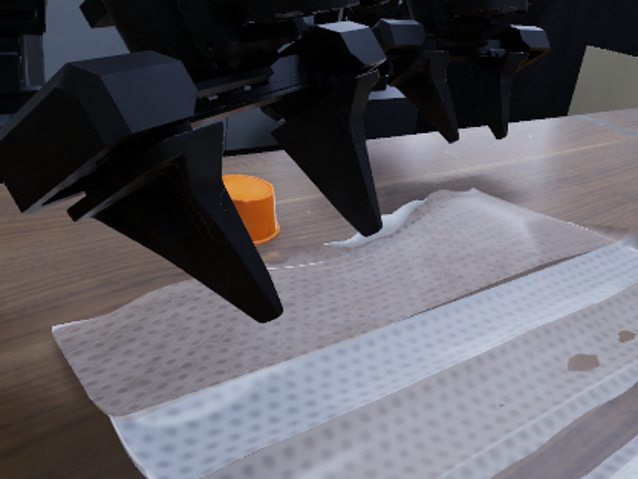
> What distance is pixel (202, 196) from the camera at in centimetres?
20.7
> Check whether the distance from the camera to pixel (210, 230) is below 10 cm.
no
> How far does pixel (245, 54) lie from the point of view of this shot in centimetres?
26.4
